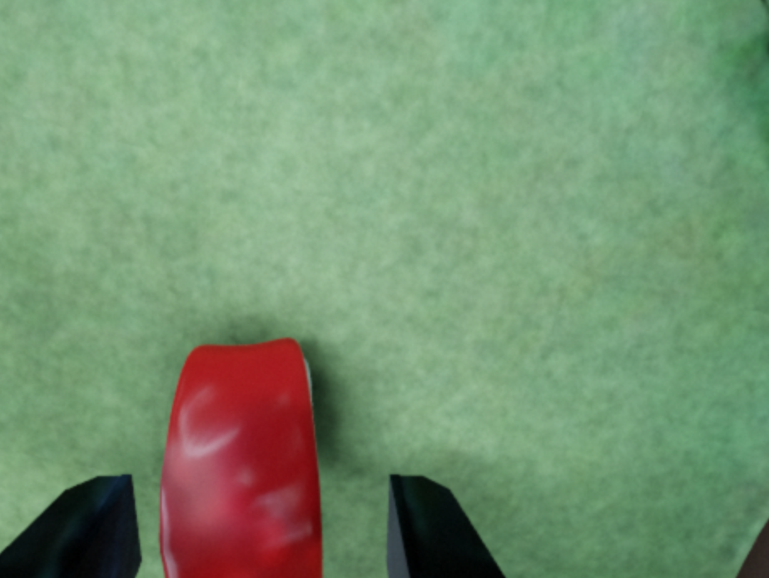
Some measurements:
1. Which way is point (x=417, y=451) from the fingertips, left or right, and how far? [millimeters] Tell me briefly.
35 millimeters right.
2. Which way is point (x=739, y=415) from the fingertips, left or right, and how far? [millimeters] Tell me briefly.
110 millimeters right.
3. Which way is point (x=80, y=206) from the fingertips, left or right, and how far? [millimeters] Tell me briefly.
38 millimeters left.
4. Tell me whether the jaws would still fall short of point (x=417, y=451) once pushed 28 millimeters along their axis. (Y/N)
N
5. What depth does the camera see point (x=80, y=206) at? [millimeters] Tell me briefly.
About 100 millimeters.
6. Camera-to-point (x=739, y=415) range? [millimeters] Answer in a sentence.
The depth is 115 millimeters.
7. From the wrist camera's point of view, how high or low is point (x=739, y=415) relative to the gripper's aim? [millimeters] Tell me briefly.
A correction of 9 millimeters up.
